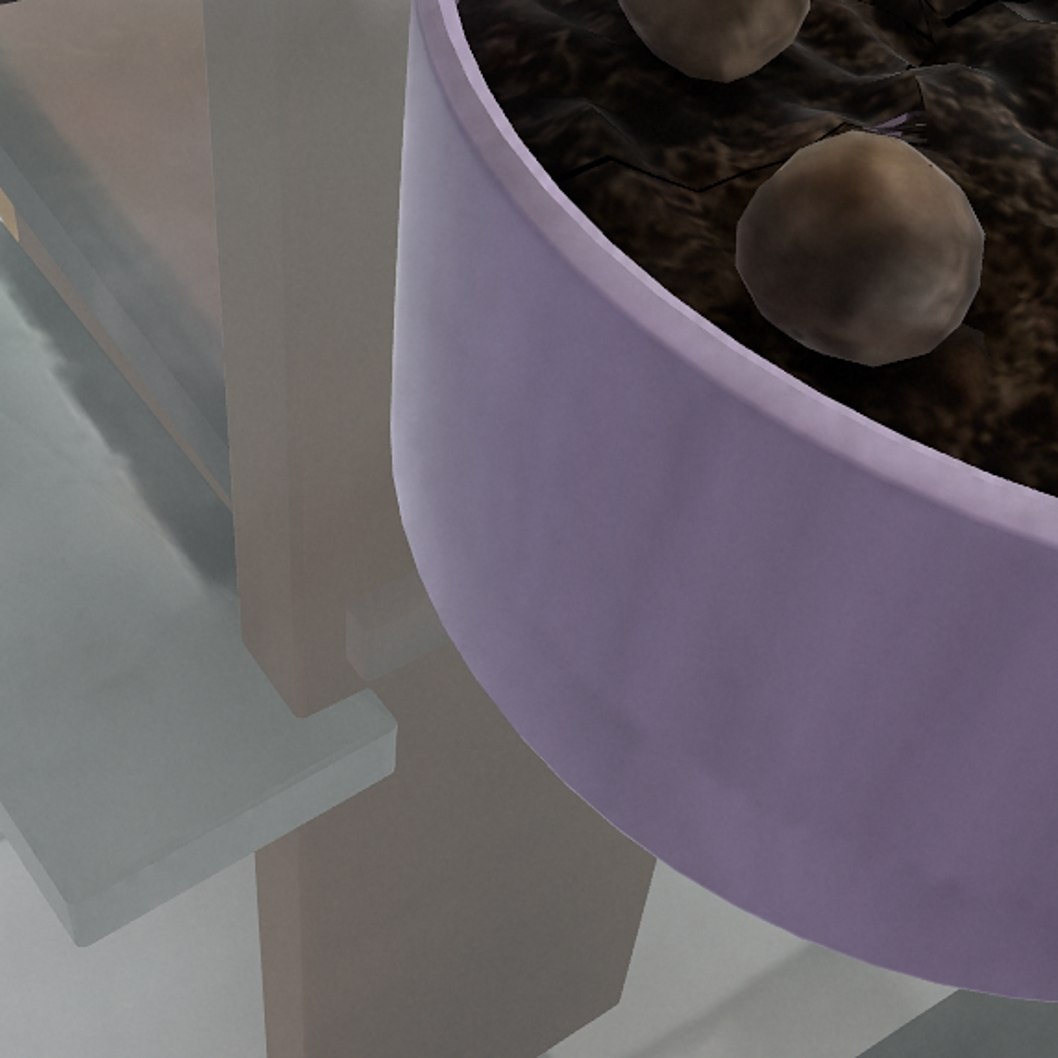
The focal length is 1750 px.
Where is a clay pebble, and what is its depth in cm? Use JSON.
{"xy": [870, 232], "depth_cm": 15.0}
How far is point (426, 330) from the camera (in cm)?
17.7
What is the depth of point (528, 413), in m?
0.16
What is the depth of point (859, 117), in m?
0.19
